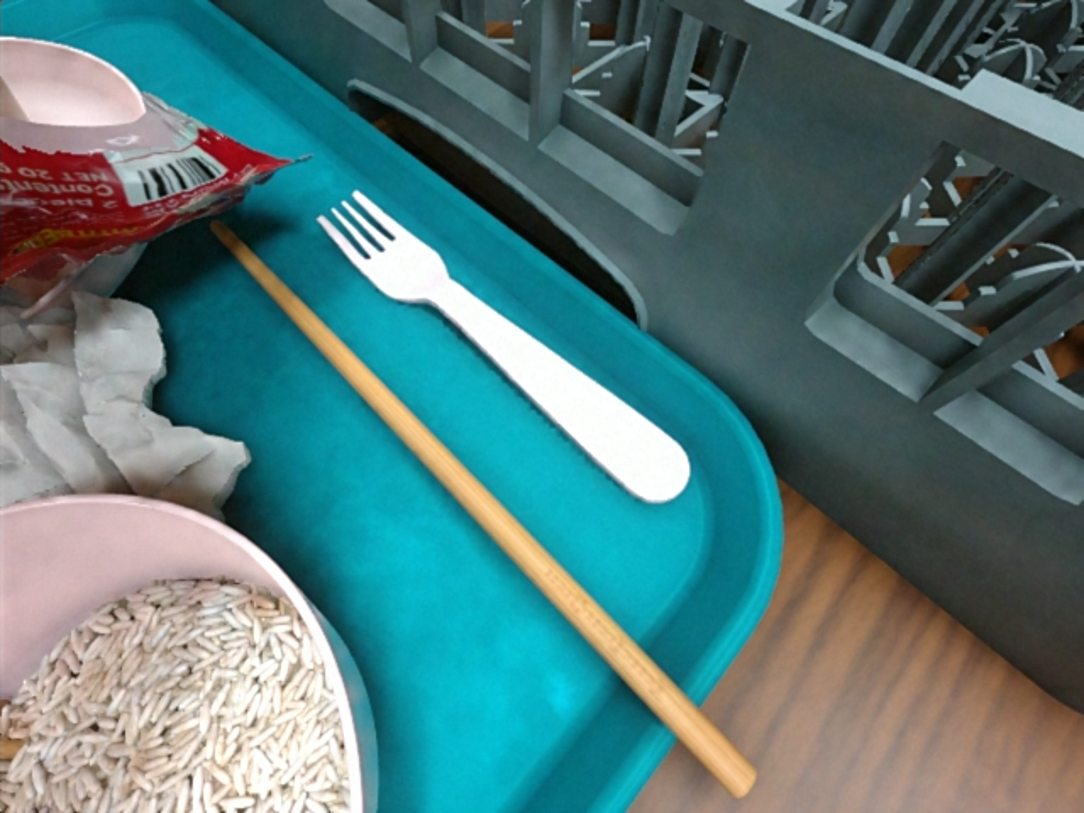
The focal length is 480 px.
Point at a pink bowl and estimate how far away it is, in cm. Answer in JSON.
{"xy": [43, 568], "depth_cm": 10.4}
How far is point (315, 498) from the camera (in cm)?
14.1
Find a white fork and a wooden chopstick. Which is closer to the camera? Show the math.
White fork: at (414, 282), depth ≈ 17.4 cm
Wooden chopstick: at (725, 768), depth ≈ 9.4 cm
Compare the depths: 9.4 < 17.4
Closer: wooden chopstick
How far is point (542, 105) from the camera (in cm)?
12.5
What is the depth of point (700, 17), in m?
0.085
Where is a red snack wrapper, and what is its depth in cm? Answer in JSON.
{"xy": [44, 168], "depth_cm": 14.6}
